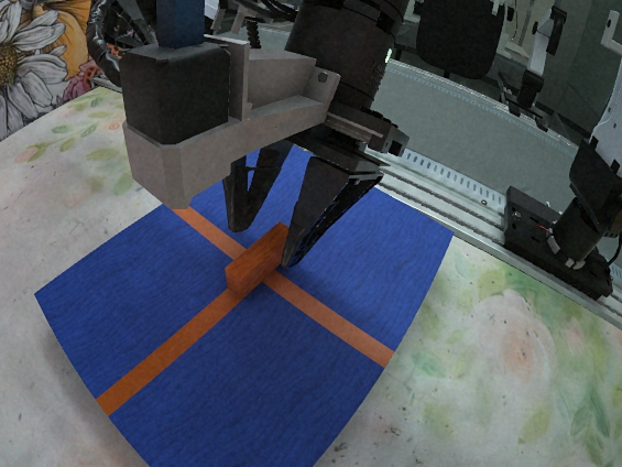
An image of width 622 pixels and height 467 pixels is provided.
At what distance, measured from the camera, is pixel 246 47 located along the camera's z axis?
82 millimetres

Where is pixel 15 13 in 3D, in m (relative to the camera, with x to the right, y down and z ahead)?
(-0.535, -0.402, 0.283)

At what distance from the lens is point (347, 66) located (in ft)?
0.44

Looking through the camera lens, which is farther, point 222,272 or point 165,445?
point 222,272

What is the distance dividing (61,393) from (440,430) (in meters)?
0.30

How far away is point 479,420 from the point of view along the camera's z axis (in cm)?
20.7

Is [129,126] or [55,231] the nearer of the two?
[129,126]

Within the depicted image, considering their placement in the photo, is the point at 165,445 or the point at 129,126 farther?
the point at 165,445

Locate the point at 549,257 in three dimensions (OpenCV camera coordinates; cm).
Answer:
(29.4, 3.5, 31.0)

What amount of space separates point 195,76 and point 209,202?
0.658ft

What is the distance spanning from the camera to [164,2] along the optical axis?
0.212 feet

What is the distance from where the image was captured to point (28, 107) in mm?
417

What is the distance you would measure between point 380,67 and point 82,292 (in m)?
0.25

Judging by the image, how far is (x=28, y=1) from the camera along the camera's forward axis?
0.952ft

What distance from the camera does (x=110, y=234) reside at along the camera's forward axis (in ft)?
0.90

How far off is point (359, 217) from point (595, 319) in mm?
352

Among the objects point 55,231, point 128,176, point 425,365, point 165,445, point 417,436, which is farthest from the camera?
point 128,176

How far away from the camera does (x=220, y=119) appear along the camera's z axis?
0.308ft

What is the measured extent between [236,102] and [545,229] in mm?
405

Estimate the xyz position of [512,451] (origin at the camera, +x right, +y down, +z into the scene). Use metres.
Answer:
(0.178, 0.186, 0.187)

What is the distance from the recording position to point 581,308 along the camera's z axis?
11.44 inches

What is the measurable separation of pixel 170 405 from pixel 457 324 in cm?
24.6

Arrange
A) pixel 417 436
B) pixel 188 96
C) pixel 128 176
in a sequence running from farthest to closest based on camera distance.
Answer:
1. pixel 128 176
2. pixel 417 436
3. pixel 188 96
